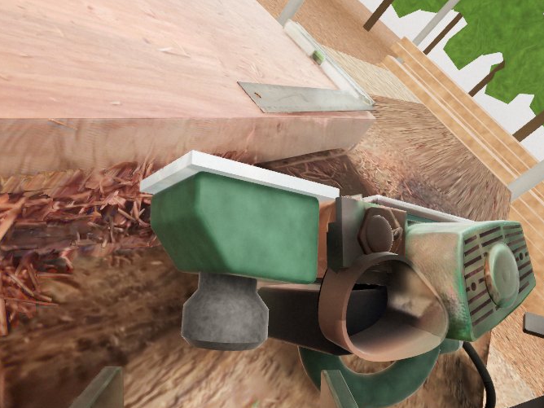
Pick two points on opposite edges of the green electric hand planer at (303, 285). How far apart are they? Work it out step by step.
Real span ≈ 20.7 cm
Endpoints: (169, 256), (493, 328)
Span in the image = √((493 - 169)² + (328 - 256)²) = 332 px
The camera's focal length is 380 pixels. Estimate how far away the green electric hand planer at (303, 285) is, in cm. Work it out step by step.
Depth = focal length × real span / span in the image = 380 × 20.7 / 332 = 23.7 cm
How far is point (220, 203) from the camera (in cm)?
20.2
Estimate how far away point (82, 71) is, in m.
0.25
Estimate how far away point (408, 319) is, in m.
0.24
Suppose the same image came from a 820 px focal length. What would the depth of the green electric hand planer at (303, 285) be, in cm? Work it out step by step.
Depth = focal length × real span / span in the image = 820 × 20.7 / 332 = 51.1 cm
